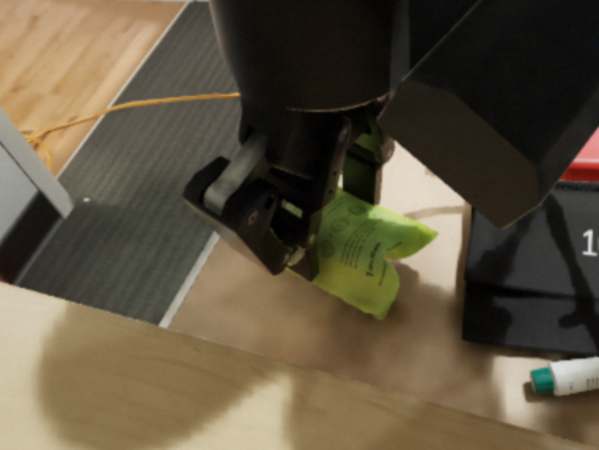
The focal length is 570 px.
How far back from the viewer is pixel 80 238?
1.346m

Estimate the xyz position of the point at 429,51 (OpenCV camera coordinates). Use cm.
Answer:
(2.7, -3.5, 11.9)

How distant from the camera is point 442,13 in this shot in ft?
0.422

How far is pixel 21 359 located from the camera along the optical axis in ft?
0.799

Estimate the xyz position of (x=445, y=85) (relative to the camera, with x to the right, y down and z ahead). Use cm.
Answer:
(2.7, -2.6, 10.9)

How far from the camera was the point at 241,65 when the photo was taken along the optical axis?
0.188m

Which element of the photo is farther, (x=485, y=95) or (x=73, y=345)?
(x=73, y=345)

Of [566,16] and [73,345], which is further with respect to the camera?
[73,345]

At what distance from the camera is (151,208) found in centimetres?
136.5

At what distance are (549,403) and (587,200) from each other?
0.376ft

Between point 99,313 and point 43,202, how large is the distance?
46.80 inches

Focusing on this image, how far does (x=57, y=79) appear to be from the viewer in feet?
5.821

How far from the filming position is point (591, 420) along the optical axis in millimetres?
254

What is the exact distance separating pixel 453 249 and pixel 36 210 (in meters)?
1.203

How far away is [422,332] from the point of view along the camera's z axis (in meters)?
0.296

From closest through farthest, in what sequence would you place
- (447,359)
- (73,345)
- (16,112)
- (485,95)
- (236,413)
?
(485,95)
(236,413)
(73,345)
(447,359)
(16,112)

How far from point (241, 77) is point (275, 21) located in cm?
3.4
